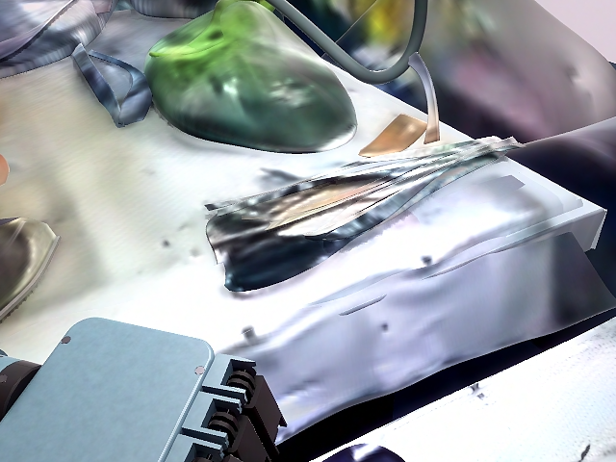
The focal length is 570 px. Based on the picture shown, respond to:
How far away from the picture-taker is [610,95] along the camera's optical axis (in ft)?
4.931

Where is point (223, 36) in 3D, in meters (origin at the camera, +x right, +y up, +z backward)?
(-0.131, 0.304, -0.890)

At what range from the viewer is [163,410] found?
290 millimetres

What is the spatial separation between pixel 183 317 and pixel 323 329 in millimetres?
120

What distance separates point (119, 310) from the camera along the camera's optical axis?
1.592ft

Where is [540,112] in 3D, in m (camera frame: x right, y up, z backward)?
(0.573, 0.293, -1.385)

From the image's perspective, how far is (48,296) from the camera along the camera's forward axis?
50.2cm

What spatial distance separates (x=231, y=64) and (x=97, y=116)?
206mm

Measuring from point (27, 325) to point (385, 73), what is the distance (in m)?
0.462

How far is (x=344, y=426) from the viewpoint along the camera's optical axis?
1138mm

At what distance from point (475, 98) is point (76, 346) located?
121.3cm

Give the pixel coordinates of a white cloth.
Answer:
[310,377]

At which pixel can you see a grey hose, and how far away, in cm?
(421, 21), 67.2 cm

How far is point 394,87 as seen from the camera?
1381 mm

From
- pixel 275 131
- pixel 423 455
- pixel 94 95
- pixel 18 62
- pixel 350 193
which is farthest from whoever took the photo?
pixel 18 62

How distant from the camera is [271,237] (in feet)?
1.787

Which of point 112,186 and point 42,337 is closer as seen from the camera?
point 42,337

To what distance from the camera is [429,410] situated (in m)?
0.458
